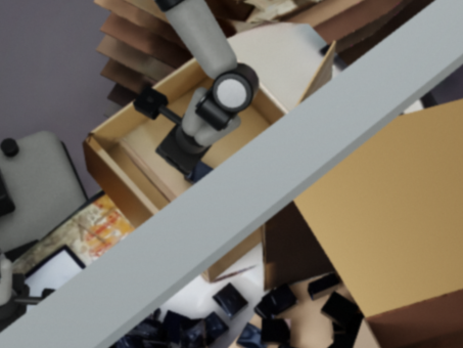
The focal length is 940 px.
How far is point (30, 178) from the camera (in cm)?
230.3
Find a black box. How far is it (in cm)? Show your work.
Position in the image: (275, 325)
Edges: (260, 331), (290, 332)
Size in the image = sqrt((290 - 260)**2 + (332 - 331)**2) = 30 px
Actual size ~ 5.1 cm
Depth = focal length * actual size / size in the image = 940 * 5.1 / 30 = 159.8 cm
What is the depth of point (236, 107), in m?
1.425
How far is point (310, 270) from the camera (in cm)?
167.8
